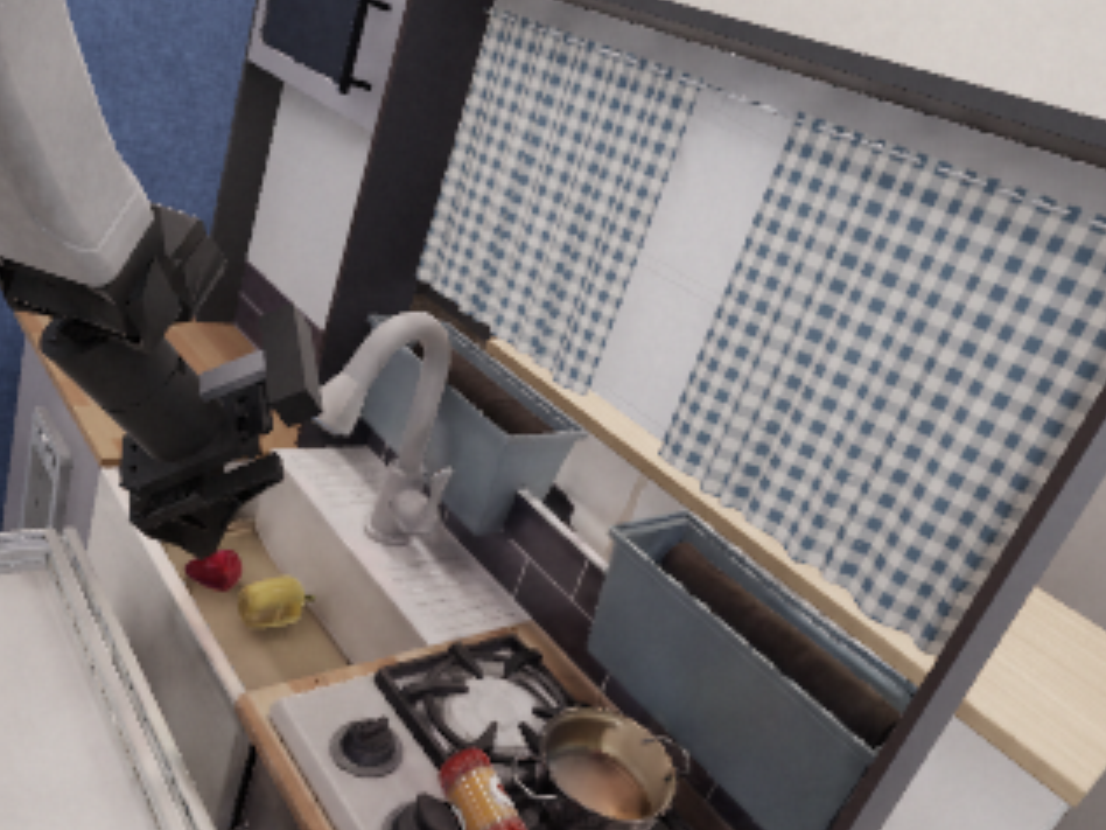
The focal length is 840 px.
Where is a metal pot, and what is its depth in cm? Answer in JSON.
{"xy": [607, 800], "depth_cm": 57.4}
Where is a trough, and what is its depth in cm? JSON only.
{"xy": [477, 488], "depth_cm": 78.1}
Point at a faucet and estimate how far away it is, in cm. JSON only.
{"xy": [428, 327], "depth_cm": 71.9}
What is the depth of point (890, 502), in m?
0.543
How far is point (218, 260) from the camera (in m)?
0.566
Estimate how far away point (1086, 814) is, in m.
1.398
